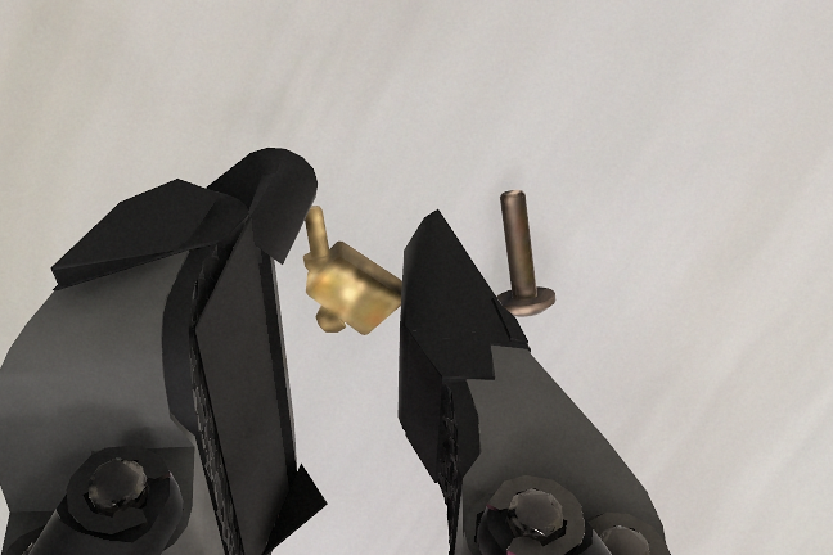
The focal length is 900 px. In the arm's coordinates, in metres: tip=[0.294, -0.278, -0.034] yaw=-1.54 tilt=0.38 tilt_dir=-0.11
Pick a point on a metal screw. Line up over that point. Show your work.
Metal screw: at (512, 201)
Going straight down, the gripper lands at: (340, 177)
Error right in the image ≈ 0.032 m
Error up in the image ≈ -0.005 m
Image right, in the arm's axes = (cos(yaw), sin(yaw)) = (cos(-1.54), sin(-1.54)) = (0.031, -1.000)
Image up, in the arm's axes = (-sin(yaw), cos(yaw)) = (1.000, 0.031)
Move = error right · image right + error up · image up = 0.032 · (0.031, -1.000) + (-0.005) · (1.000, 0.031) = (-0.004, -0.032) m
New position = tip + move = (0.294, -0.278) + (-0.004, -0.032) = (0.290, -0.310) m
Length of the move = √((-0.004)² + (-0.032)²) = 0.032 m
Lined up already (within 0.02 m)? 0.032 ≥ 0.02, so no
